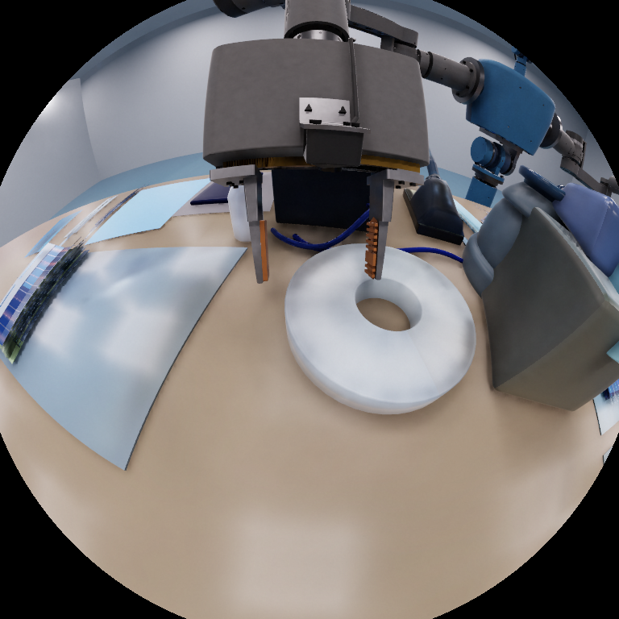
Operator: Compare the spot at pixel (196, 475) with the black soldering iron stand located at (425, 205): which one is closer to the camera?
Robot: The spot at pixel (196, 475).
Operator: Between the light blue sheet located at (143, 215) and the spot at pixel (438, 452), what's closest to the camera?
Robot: The spot at pixel (438, 452).
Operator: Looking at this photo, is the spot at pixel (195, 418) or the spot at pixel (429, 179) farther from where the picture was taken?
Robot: The spot at pixel (429, 179).
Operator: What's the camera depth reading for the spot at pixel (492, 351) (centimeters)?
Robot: ~15.2 cm.
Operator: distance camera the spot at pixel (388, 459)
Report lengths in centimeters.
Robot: ~11.4 cm.
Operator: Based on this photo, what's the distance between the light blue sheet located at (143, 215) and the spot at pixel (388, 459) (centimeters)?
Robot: ~48.8 cm.
